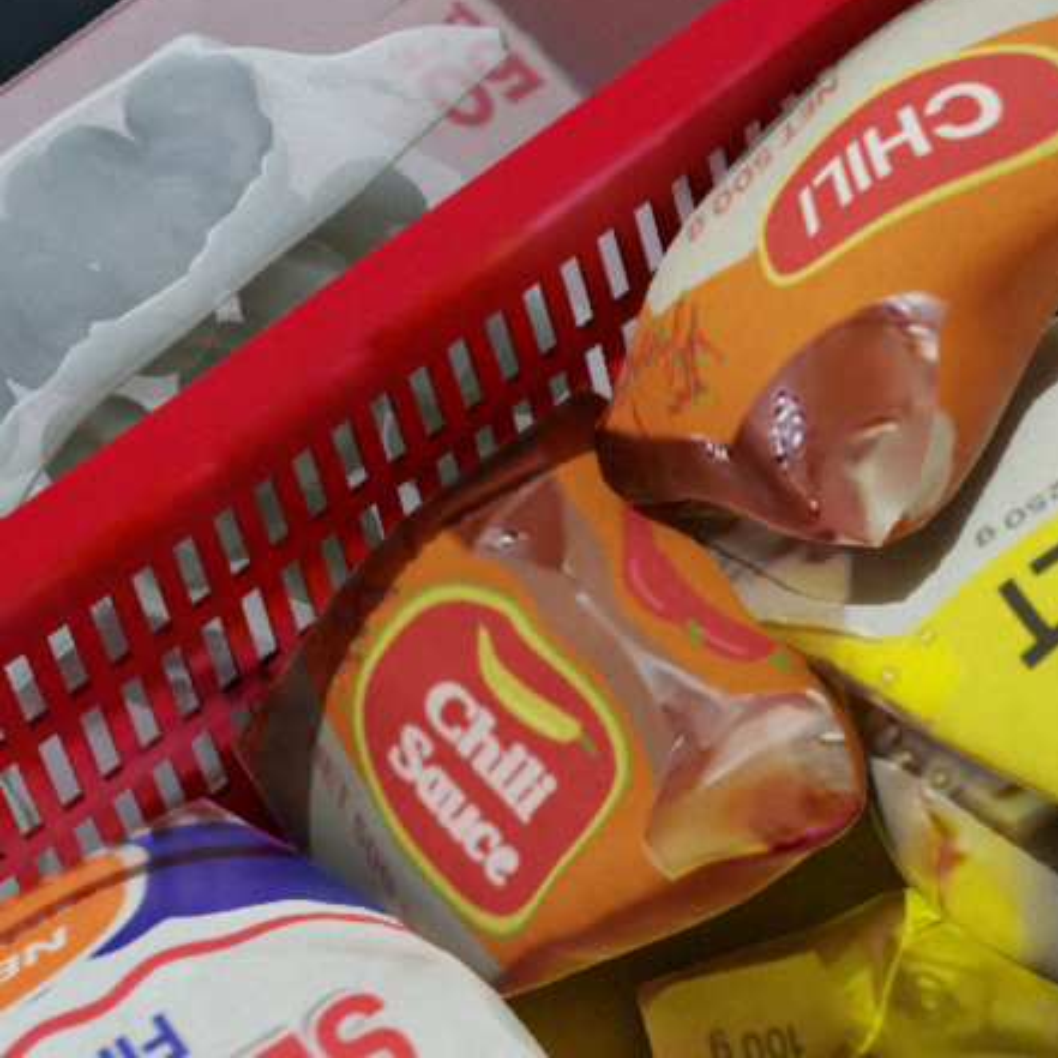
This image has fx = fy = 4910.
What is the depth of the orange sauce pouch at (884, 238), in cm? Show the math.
Actual span ≈ 6.4 cm
Endpoints: (750, 146), (1036, 343)
Apparent span = sqrt((1036 - 750)^2 + (343 - 146)^2) = 347 px
Depth = focal length * actual span / apparent span = 4910 * 6.4 / 347 = 90.6 cm
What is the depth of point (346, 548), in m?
0.87
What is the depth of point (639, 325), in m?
0.86
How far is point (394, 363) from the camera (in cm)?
84.2
